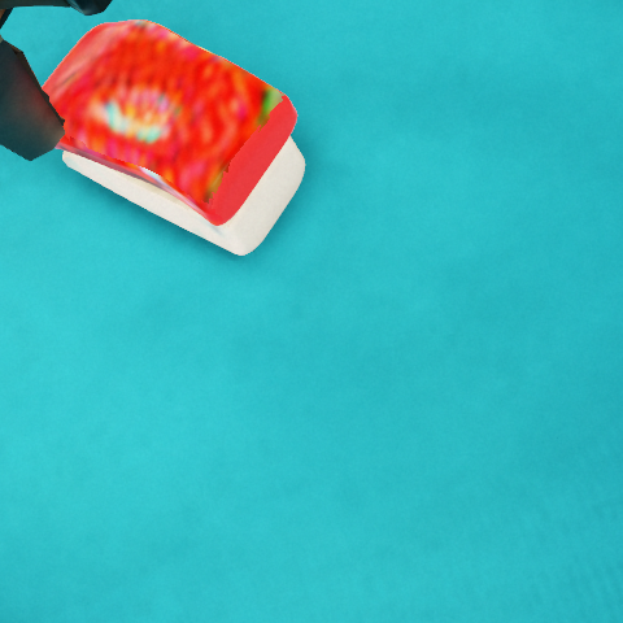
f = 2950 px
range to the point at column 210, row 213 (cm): 57
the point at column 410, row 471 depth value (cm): 56
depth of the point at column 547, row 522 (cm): 55
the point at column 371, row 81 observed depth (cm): 60
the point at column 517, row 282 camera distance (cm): 57
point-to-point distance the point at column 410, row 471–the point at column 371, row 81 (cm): 8
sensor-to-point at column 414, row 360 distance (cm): 57
